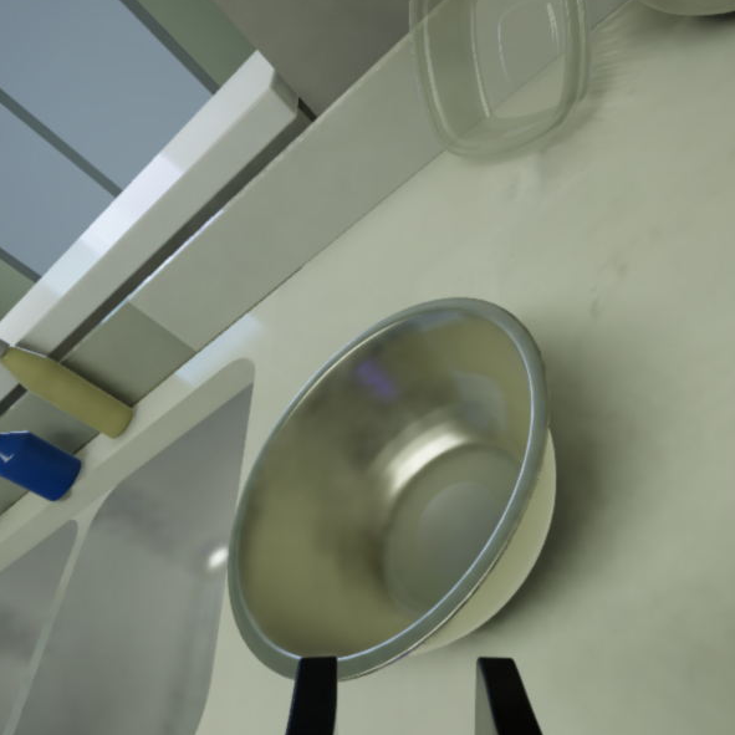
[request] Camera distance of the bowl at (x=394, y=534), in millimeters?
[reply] 362 millimeters
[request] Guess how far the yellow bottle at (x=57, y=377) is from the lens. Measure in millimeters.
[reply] 765 millimeters
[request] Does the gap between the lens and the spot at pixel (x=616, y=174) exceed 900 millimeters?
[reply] nope
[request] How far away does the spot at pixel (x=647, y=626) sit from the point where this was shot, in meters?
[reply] 0.240 meters
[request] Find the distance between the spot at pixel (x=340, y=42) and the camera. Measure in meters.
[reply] 0.597 meters
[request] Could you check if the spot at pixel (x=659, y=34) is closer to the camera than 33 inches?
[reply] yep
